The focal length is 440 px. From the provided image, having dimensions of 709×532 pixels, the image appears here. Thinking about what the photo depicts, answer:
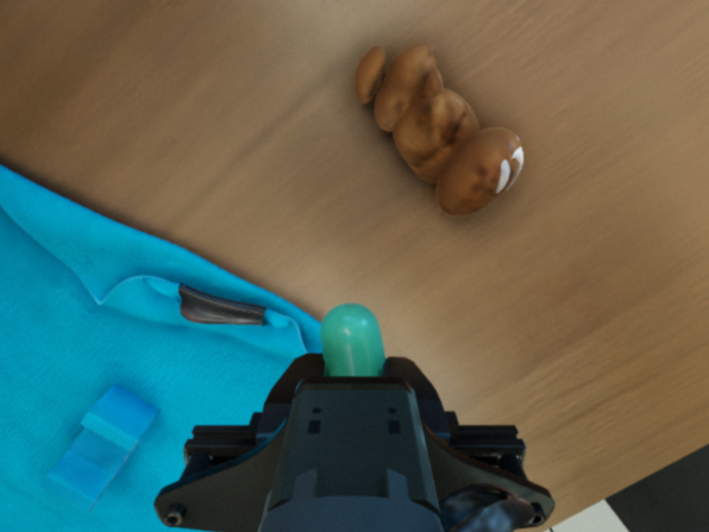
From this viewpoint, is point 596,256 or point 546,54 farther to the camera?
point 596,256

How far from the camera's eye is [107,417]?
0.229m

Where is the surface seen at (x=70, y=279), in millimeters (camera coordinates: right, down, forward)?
(-151, 7, 234)

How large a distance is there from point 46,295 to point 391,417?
224 mm

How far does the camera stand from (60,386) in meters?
0.252

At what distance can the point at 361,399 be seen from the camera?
9.8 centimetres

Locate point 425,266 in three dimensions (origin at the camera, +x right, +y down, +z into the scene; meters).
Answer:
(0.037, 0.000, 0.231)

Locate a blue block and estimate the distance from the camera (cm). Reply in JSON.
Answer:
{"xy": [100, 423], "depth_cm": 22.6}

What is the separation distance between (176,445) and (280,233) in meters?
0.148

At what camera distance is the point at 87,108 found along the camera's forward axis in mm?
211

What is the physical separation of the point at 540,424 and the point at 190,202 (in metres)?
0.233

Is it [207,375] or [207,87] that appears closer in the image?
[207,87]

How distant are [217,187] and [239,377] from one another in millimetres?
107

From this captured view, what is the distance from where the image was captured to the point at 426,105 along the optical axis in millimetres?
187

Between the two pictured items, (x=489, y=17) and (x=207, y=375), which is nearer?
(x=489, y=17)

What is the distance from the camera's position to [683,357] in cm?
24.3

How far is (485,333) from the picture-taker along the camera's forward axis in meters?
0.242

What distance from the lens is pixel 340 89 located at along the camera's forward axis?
0.676 feet
